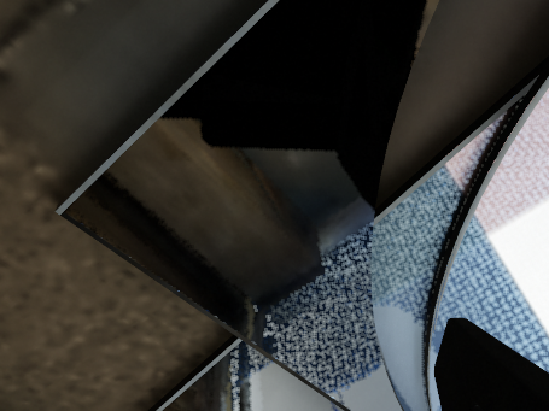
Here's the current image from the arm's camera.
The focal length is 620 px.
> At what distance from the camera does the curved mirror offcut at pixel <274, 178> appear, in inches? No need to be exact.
5 in
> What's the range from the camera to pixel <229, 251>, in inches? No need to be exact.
5 in
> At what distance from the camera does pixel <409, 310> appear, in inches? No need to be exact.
6 in
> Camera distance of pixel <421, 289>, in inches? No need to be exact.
6 in
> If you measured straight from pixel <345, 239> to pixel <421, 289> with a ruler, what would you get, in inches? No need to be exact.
1 in
